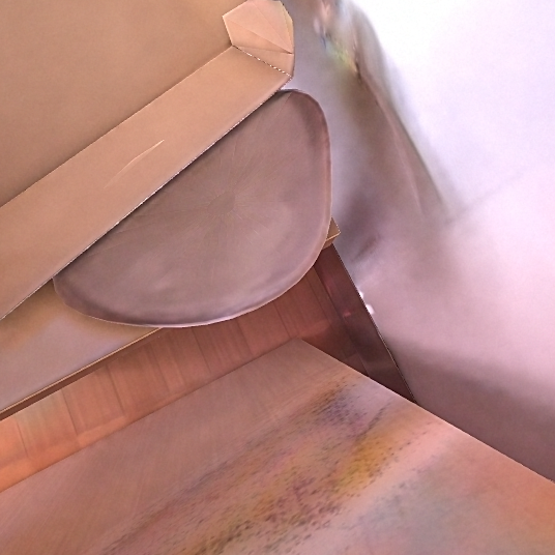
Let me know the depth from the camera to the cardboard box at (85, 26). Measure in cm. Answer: The camera is 45.8 cm from the cardboard box at (85, 26).
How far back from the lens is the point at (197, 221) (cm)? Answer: 44.0 cm from the camera.
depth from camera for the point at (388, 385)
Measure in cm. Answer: 107.4 cm, roughly.
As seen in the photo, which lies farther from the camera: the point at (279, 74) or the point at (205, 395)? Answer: The point at (205, 395) is deeper.
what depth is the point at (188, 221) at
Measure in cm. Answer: About 43.9 cm.
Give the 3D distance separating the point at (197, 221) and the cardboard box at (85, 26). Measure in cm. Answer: Estimated: 22.4 cm.
